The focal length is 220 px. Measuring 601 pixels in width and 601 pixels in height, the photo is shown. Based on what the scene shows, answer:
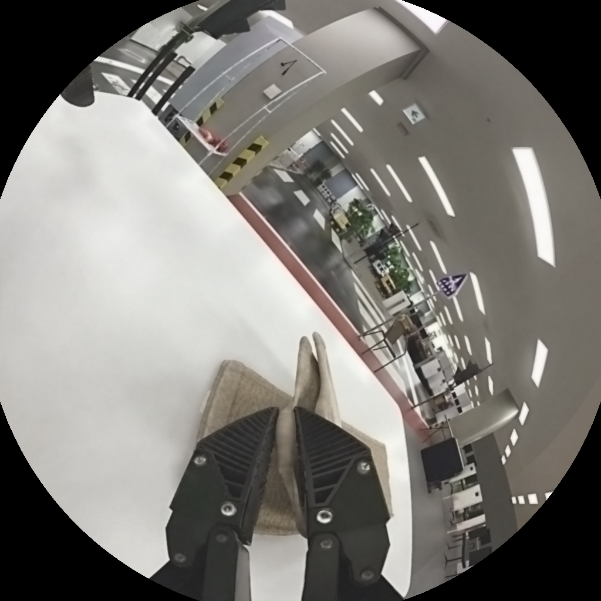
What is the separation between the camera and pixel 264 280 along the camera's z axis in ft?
1.157

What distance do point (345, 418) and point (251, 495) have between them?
31.5cm

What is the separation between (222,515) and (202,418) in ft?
0.412

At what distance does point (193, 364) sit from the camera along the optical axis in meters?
0.174

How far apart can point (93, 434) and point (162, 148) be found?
1.438ft

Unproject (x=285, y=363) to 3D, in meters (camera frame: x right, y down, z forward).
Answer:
(-0.020, 0.084, 0.283)

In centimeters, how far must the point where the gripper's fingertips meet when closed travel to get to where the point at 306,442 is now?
3.8

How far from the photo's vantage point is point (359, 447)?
0.073m

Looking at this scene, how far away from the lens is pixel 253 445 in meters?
0.076

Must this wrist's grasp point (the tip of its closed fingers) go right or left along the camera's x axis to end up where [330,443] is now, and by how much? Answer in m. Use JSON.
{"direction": "right", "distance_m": 0.021}

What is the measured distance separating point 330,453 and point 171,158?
462 millimetres

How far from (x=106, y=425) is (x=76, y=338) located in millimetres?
64

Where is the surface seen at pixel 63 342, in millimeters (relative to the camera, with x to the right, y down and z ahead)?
(-163, 29, 84)

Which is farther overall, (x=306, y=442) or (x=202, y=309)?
(x=202, y=309)

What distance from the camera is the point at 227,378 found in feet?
0.602

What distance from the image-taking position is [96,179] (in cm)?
14.6

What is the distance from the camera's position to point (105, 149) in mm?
164

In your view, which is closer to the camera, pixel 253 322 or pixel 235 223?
pixel 253 322

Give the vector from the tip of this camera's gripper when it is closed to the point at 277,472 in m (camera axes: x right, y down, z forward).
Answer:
(-0.014, 0.099, 0.049)

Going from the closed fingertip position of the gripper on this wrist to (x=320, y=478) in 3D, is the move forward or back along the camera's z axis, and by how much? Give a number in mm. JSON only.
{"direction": "back", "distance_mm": 55}

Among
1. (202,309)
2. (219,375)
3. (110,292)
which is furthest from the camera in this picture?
(202,309)

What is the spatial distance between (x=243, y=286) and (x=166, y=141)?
0.359 meters

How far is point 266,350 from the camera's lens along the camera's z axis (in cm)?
26.7

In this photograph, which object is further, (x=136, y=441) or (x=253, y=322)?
(x=253, y=322)

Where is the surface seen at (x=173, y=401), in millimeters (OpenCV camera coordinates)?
(-100, 80, 139)

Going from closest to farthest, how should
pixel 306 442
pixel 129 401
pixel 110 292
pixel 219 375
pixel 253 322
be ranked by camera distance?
pixel 306 442 → pixel 129 401 → pixel 110 292 → pixel 219 375 → pixel 253 322

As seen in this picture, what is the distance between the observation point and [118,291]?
14.1 centimetres
